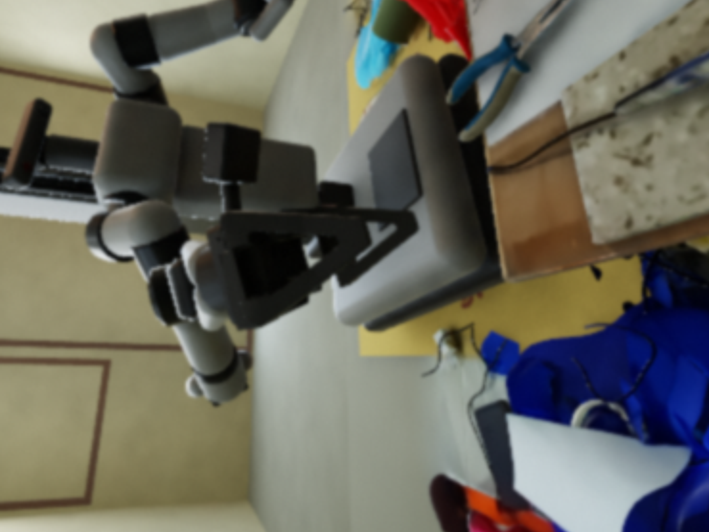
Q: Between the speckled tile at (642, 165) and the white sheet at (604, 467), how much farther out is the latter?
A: roughly 29.0 centimetres
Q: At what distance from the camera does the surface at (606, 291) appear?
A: roughly 63.6 centimetres
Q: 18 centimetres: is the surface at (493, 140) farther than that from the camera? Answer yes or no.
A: yes
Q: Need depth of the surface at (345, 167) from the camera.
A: roughly 100.6 centimetres
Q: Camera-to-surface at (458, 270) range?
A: roughly 67.1 centimetres
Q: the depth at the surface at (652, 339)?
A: roughly 54.2 centimetres
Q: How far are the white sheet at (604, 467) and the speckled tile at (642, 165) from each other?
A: roughly 43.9 centimetres
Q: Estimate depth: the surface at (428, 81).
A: roughly 76.9 centimetres
